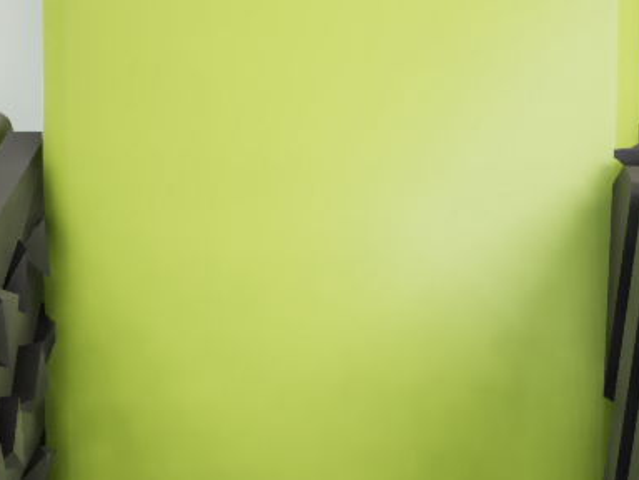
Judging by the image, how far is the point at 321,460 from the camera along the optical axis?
61 millimetres

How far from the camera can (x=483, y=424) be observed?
61 mm

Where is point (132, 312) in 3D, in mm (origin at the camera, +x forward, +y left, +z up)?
(61, 9, -3)

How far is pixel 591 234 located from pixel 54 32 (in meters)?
0.027

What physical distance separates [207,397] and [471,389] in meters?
0.013

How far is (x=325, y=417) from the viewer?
61 mm

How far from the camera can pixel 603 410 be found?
0.061m

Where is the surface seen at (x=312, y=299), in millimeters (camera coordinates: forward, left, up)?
(60, 0, -3)

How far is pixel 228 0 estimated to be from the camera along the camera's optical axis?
0.195 ft

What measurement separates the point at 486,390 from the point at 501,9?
0.059ft

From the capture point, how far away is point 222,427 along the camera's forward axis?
0.200 ft

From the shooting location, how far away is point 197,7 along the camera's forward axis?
0.059 meters

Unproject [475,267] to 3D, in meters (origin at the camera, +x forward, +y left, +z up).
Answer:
(0.060, -0.007, -0.001)

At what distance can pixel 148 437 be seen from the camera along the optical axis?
61 millimetres

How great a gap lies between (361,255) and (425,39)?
0.035ft

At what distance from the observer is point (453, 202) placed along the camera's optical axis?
6.0 centimetres
